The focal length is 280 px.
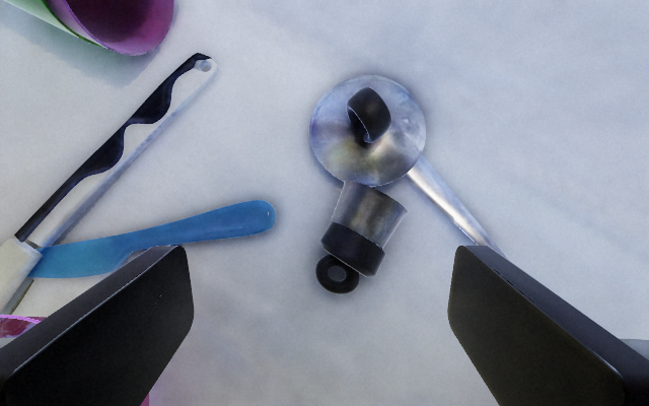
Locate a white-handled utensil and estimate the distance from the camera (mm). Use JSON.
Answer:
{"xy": [141, 127], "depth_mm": 185}

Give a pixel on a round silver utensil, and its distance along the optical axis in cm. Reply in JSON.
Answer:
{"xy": [386, 135], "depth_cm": 17.7}

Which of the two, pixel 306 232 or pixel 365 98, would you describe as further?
pixel 306 232

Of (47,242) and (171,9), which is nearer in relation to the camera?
(47,242)

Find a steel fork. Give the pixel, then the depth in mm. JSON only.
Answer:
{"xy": [435, 189], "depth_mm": 187}

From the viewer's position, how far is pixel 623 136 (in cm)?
15.3

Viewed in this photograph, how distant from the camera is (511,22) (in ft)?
0.45

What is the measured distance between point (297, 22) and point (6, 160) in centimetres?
21.7

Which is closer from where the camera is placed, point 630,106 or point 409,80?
point 630,106

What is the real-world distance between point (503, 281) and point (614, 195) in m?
0.21

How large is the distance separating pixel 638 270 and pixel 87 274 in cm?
35.8

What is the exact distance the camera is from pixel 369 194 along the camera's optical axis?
15.2 cm

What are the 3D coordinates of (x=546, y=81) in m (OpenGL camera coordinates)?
(0.119, 0.065, -0.151)

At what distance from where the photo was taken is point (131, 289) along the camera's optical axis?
4.7 cm

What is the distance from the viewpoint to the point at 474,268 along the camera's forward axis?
58 millimetres

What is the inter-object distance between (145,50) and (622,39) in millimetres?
266

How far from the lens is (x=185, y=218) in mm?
179

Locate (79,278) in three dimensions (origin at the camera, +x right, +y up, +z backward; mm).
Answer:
(-153, -47, -175)

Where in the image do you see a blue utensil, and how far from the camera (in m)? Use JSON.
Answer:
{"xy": [236, 222], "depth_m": 0.176}

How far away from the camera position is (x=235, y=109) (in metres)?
0.20

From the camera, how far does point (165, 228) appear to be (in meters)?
0.18
